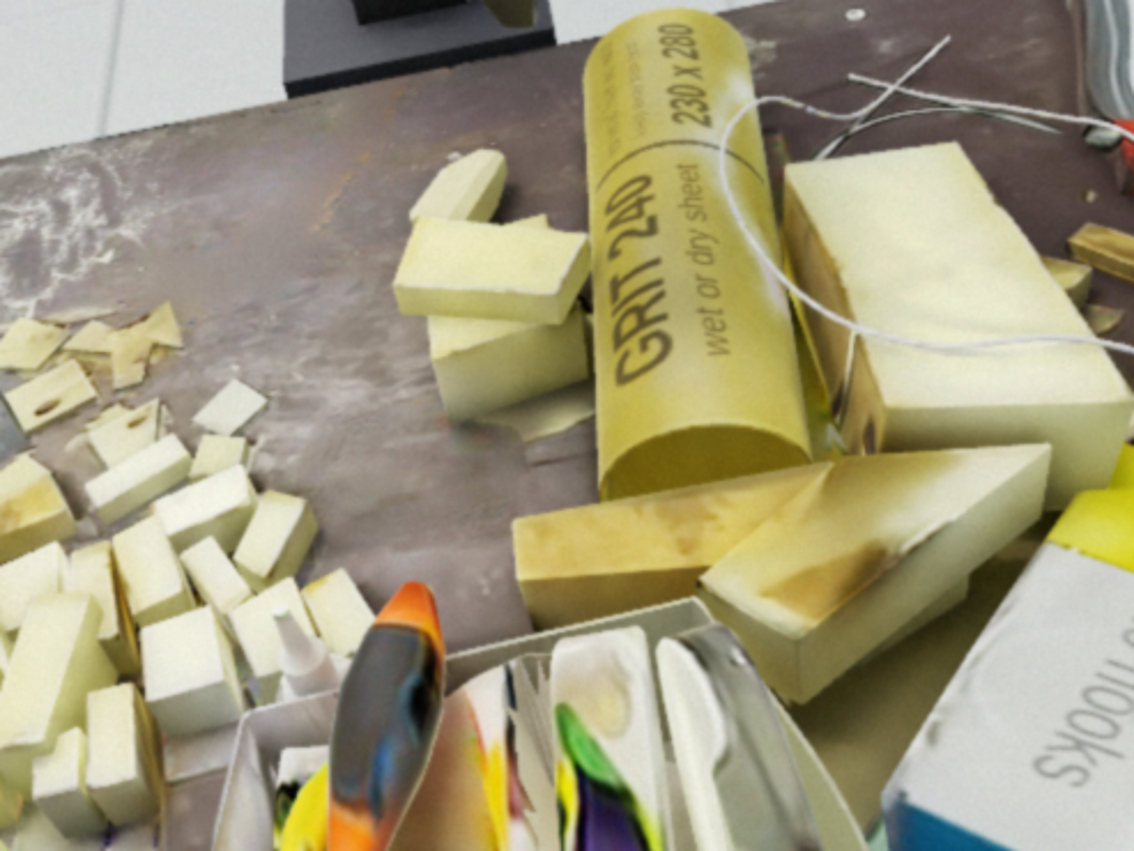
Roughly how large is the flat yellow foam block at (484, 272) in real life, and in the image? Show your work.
True size ≈ 7.0 cm
Edges: (400, 264), (583, 282)
Size in the image = √((583 − 400)² + (282 − 264)²) = 184 px
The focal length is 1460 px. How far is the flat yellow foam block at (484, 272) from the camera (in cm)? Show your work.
Depth = focal length × true size / size in the image = 1460 × 7.0 / 184 = 55.5 cm
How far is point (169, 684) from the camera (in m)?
0.480
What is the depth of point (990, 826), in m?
0.398
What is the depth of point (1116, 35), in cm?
61.6
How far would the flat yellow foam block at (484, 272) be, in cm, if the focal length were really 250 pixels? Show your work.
Depth = focal length × true size / size in the image = 250 × 7.0 / 184 = 9.5 cm
